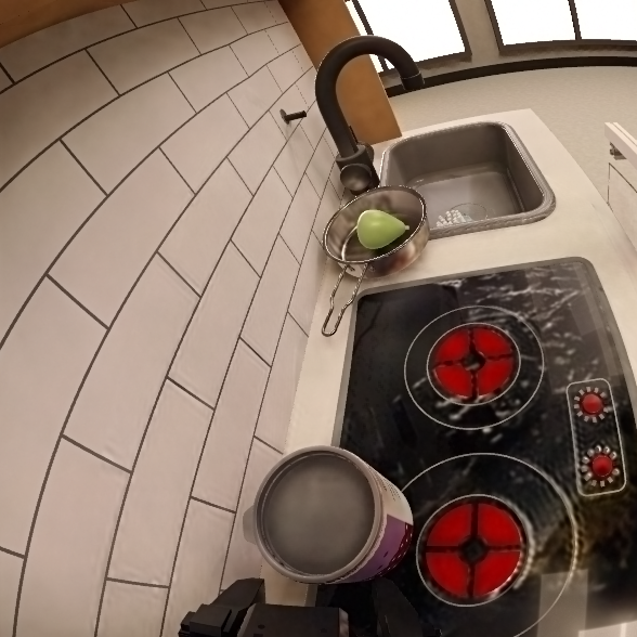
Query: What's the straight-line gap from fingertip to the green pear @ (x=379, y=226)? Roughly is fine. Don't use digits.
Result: ten inches
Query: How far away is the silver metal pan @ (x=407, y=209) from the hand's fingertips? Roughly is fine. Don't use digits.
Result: twelve inches
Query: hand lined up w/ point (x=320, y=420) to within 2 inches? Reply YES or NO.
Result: NO
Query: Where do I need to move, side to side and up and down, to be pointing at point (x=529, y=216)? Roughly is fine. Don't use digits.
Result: right: seven inches, up: nine inches
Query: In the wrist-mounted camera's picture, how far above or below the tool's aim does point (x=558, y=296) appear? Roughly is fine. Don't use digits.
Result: up: six inches
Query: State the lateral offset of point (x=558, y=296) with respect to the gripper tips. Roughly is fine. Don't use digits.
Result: right: six inches
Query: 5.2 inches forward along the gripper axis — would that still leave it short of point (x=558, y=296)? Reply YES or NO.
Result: NO
